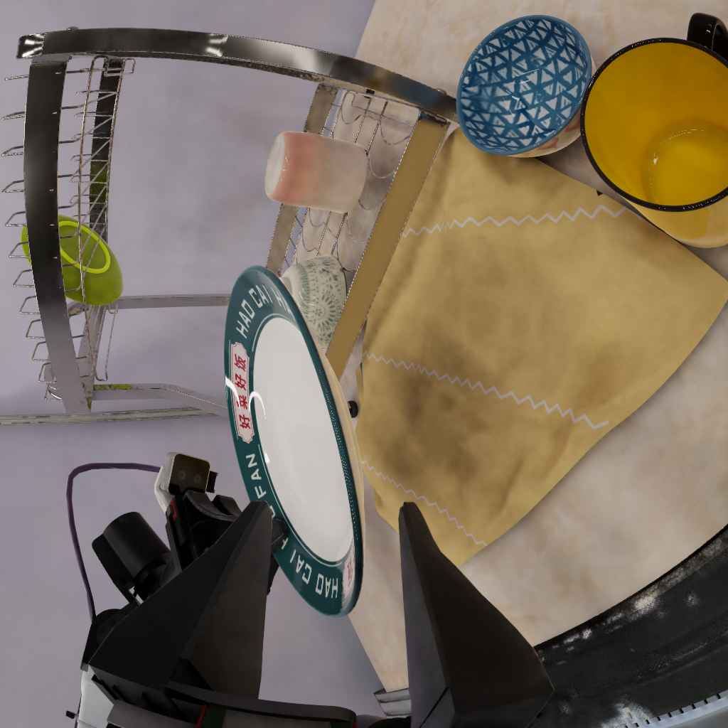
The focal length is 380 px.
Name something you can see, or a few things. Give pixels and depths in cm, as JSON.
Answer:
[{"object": "white plate", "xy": [325, 478], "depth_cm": 19.1}, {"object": "silver dish rack", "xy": [428, 137], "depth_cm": 26.4}, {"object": "pink mug", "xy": [339, 181], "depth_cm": 35.8}, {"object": "blue patterned bowl", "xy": [520, 60], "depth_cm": 20.8}]

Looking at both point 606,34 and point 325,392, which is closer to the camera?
point 325,392

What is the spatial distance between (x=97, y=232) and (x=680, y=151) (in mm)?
640

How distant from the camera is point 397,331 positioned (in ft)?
1.271

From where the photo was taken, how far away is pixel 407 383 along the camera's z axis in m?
0.383

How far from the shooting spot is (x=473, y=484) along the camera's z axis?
29.9 centimetres

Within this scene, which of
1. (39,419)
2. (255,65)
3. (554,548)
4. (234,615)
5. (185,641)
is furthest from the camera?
(39,419)

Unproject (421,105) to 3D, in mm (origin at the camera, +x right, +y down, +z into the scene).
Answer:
(45, -204, 245)

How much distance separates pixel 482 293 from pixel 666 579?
0.256 metres

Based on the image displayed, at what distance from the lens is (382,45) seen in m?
0.413

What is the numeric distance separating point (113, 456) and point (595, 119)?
0.969 metres

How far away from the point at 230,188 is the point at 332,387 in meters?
0.624

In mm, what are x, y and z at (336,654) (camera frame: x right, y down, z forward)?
(-51, 541, 552)

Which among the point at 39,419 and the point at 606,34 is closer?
the point at 606,34

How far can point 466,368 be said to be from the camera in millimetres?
303

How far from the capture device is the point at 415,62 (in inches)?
14.05

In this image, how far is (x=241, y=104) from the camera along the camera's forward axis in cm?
50.4

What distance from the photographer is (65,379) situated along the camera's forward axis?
0.984 feet
